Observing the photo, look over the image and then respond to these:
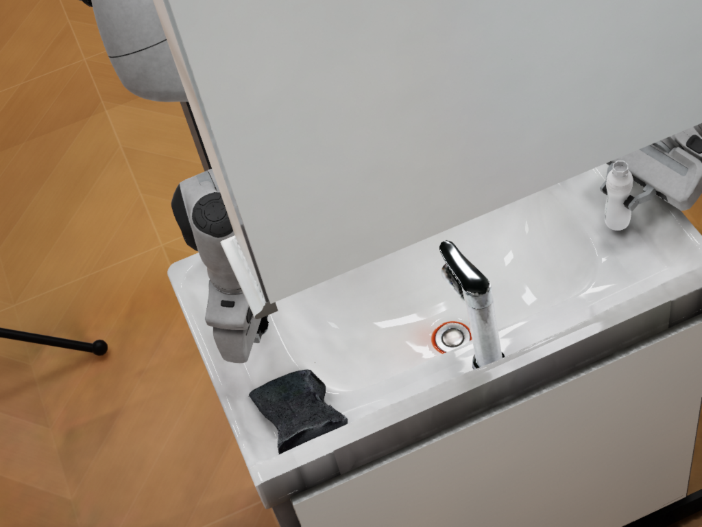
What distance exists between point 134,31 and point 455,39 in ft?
1.944

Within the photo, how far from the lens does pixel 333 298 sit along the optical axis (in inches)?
82.92

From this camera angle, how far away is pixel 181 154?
3328 millimetres

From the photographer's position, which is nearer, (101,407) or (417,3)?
(417,3)

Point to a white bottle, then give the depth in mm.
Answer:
(615, 200), 1947 mm

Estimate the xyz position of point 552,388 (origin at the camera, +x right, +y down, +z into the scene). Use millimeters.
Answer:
(308, 190, 1860)

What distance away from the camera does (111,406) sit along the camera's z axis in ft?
9.380

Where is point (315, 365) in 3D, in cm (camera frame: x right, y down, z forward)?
(-5.8, 16.7, 199.2)

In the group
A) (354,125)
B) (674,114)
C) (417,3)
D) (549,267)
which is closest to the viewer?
(417,3)

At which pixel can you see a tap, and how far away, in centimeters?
(478, 299), 174.4 centimeters

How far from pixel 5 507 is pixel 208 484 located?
1.523 feet

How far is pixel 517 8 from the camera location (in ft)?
4.102

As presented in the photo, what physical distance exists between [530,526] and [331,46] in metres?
1.266

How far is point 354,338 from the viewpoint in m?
2.088

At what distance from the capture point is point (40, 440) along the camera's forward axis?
111.37 inches

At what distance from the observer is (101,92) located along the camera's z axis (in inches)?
138.84

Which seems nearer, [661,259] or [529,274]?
[661,259]

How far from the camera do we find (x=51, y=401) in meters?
2.893

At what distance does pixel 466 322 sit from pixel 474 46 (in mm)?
901
